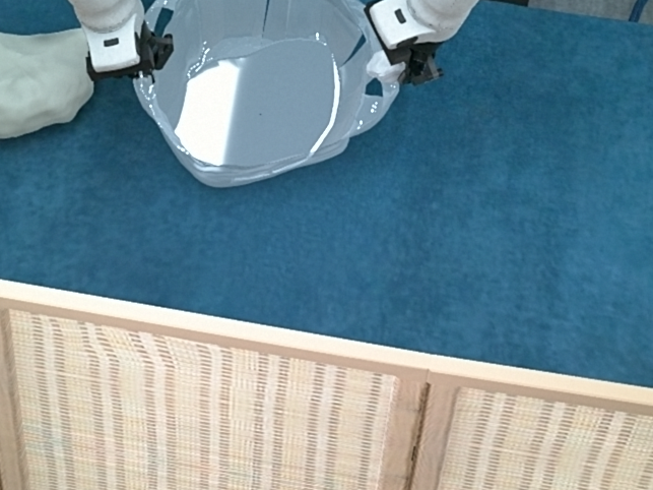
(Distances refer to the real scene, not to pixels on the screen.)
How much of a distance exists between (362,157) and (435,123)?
0.124m

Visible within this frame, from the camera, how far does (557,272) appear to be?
4094 mm

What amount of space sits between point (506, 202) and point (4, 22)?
0.799 meters

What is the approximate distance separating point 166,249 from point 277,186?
193mm

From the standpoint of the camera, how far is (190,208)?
4.107 metres

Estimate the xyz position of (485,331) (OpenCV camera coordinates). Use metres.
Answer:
(0.229, 0.125, 4.046)

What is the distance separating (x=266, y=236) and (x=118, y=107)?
0.303 meters

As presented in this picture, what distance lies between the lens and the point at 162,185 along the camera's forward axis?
412.2cm

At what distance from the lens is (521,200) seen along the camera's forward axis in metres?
4.143

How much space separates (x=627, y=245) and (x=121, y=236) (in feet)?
2.418

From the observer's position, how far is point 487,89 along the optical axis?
13.855 feet

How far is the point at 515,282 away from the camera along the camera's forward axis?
160.78 inches

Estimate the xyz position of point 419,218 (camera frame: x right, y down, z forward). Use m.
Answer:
(0.136, -0.039, 4.121)

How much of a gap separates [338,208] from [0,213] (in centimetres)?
49.1

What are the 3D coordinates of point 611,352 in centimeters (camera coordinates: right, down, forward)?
(40.9, 15.4, 404.3)

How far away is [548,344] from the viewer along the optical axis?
13.264 feet

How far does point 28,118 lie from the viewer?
13.368 feet

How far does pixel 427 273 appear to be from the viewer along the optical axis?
4082mm
